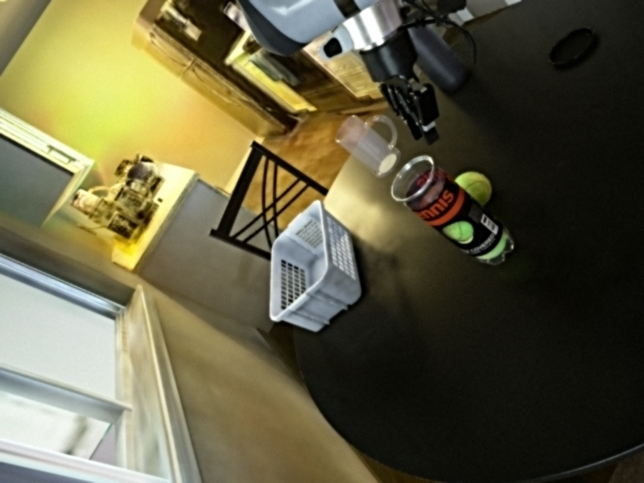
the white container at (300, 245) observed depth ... 114.7 centimeters
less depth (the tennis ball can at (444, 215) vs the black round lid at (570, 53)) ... the tennis ball can
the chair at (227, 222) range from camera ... 163.3 centimeters
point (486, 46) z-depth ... 104.5 centimeters
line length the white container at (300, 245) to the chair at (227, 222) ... 57.7 centimeters
